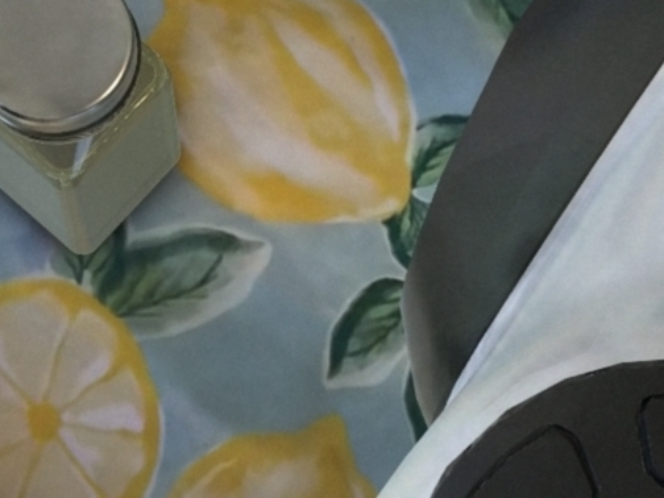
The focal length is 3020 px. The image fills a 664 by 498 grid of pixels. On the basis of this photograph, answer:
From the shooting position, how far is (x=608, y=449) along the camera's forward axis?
1.164 ft

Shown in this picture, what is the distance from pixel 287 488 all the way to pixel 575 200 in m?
0.414

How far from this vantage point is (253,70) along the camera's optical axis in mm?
836

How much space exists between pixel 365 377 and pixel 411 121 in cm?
7.4

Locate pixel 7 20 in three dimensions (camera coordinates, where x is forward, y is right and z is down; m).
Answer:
(0.730, -0.079, -0.056)

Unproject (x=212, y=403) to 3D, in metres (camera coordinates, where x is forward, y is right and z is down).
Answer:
(0.817, -0.032, 0.042)

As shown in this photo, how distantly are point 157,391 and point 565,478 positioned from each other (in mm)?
470

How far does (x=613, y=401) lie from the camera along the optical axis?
1.171 ft

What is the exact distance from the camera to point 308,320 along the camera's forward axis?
0.824 m

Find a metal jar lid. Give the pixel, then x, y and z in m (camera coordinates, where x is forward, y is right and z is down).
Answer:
[30,41], at (0.729, -0.073, -0.050)

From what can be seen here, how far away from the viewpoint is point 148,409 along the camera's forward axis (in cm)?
81.7

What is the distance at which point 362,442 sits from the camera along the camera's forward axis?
2.674 ft

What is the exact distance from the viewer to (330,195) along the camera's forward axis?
833 millimetres

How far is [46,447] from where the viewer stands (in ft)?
2.671

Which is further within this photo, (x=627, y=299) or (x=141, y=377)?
(x=141, y=377)

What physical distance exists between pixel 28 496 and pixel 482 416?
46.3 cm
